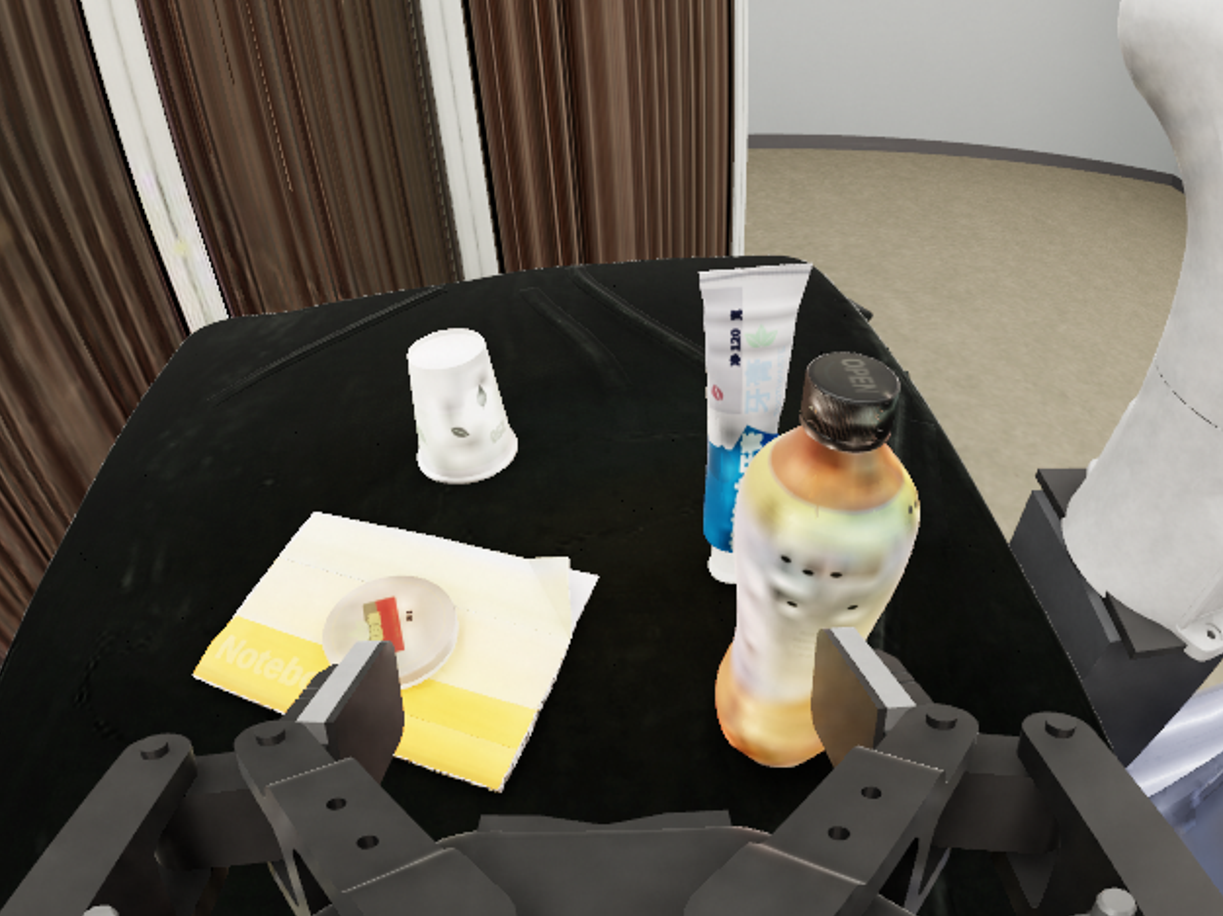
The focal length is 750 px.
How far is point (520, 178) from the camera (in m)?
1.076
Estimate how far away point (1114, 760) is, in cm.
8.4
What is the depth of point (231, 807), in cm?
10.0
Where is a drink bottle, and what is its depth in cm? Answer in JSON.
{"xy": [790, 508], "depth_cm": 23.8}
